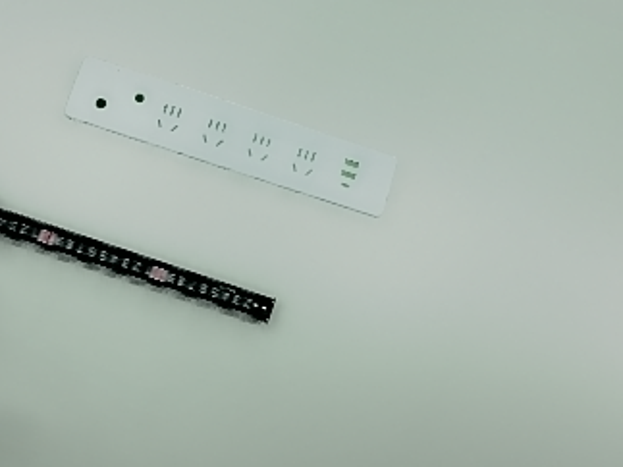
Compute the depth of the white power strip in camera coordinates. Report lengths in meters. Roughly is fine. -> Approximately 0.79 m
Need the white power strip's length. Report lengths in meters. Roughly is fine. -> Approximately 0.30 m
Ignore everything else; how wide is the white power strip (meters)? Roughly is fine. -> Approximately 0.06 m
